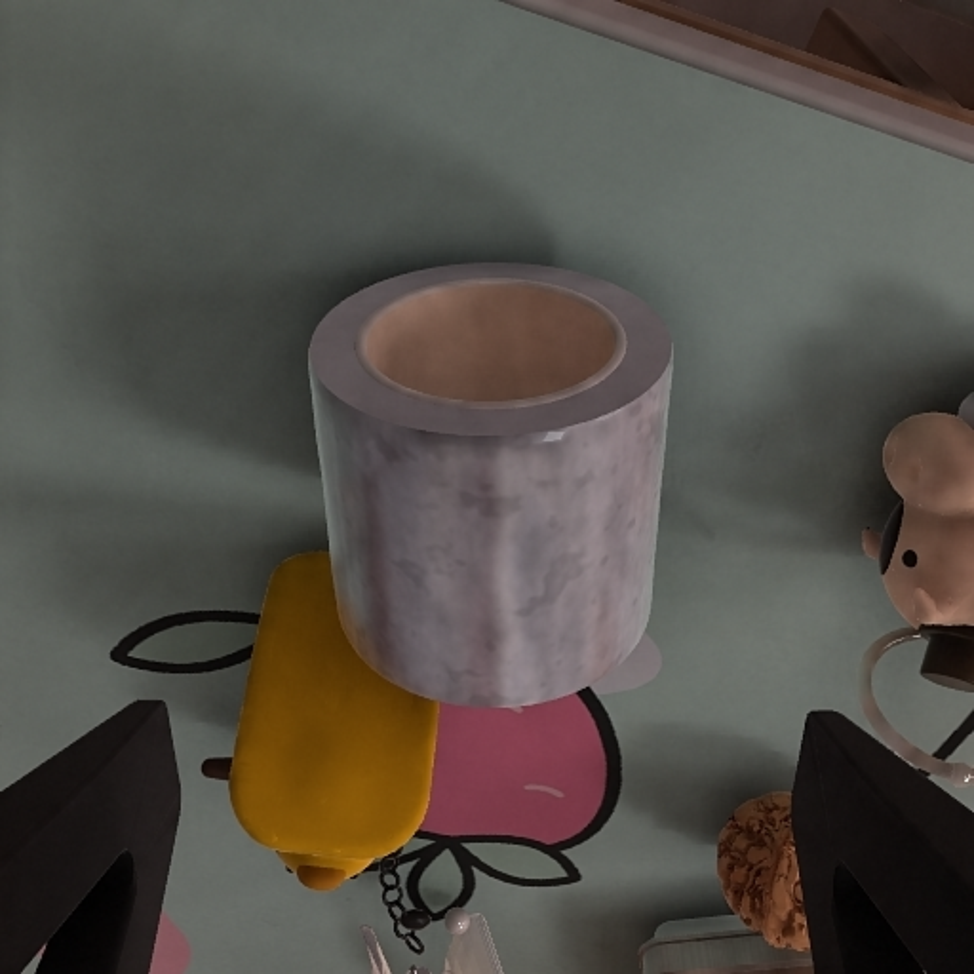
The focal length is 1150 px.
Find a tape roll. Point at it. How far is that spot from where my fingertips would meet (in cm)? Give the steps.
Where the fingertips would meet: pixel (485, 752), depth ≈ 11.7 cm
Tape roll: pixel (501, 586), depth ≈ 13.8 cm
Ahead = object depth - fingertip depth = 13.8 - 11.7 = 2.1 cm
Right of the fingertips ≈ 0.2 cm
Down from the fingertips ≈ -1.5 cm
Total distance = sqrt(ahead^2 + right^2 + down^2) = sqrt(2.1^2 + 0.2^2 + (-1.5)^2) = 2.6 cm
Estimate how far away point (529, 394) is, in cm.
16.6
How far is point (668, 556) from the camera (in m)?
0.194
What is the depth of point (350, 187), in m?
0.157
